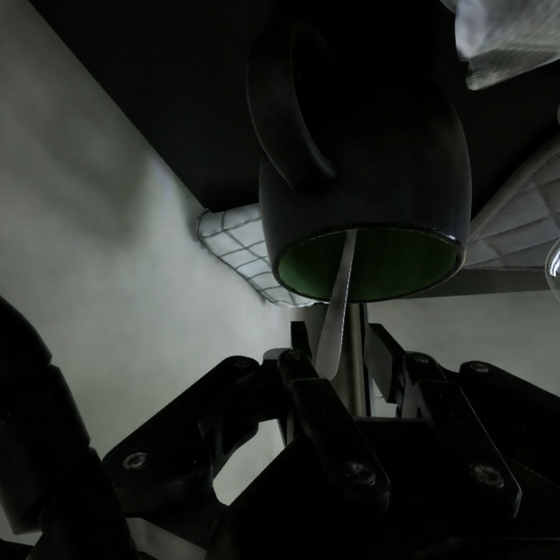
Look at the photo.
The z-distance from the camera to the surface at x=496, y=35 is 91 millimeters.
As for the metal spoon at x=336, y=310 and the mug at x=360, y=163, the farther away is the metal spoon.
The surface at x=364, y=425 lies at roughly 89 millimeters from the camera.
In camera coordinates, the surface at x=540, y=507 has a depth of 66 millimeters.
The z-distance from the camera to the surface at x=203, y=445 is 76 millimeters.
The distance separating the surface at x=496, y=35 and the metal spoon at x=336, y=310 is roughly 135 millimeters.
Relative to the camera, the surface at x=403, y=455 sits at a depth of 78 millimeters.
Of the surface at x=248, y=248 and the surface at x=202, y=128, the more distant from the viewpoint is the surface at x=248, y=248.
